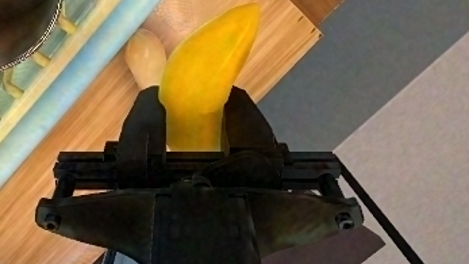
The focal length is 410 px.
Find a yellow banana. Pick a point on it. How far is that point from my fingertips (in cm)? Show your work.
Where the fingertips would meet: pixel (192, 106), depth ≈ 18.5 cm
Yellow banana: pixel (214, 54), depth ≈ 15.1 cm
Forward = object depth - fingertip depth = 15.1 - 18.5 = -3.4 cm
Right of the fingertips ≈ 0.6 cm
Down from the fingertips ≈ -2.1 cm
Total distance = √(forward² + right² + down²) = √((-3.4)² + 0.6² + (-2.1)²) = 4.0 cm
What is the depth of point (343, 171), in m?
0.748
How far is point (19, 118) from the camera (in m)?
0.237
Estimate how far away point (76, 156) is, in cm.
14.8
